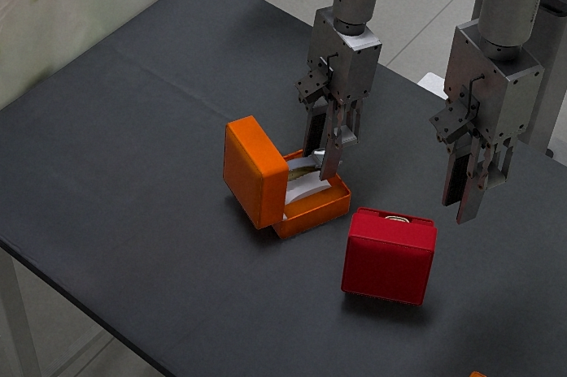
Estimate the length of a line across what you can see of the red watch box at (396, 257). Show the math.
Real span ≈ 9.9 cm
Edges: (346, 248), (431, 264)
Apparent span = sqrt((431 - 346)^2 + (264 - 248)^2) = 86 px
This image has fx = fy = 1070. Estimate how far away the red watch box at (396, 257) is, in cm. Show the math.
Distance from the camera = focal length * real span / apparent span = 1070 * 9.9 / 86 = 123.2 cm
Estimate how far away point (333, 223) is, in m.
1.396
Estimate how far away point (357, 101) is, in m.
1.262
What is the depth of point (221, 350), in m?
1.259
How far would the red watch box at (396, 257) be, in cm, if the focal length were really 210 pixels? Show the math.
Distance from the camera = focal length * real span / apparent span = 210 * 9.9 / 86 = 24.2 cm
